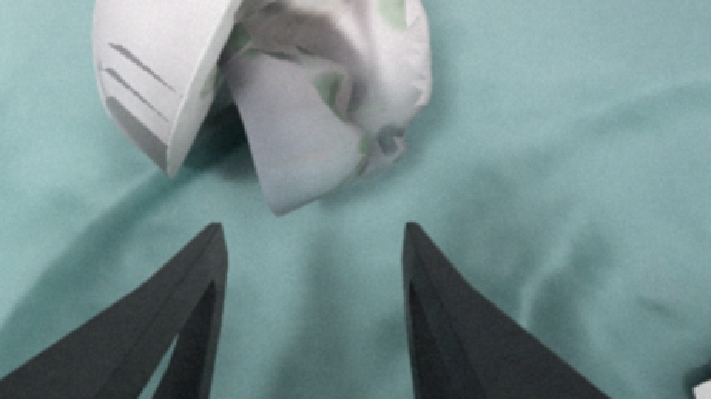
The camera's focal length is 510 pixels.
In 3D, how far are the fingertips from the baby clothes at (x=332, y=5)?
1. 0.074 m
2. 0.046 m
1. 0.074 m

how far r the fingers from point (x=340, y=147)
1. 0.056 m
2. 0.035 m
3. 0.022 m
2. 0.035 m

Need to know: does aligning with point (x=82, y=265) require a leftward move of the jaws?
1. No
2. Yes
2. Yes

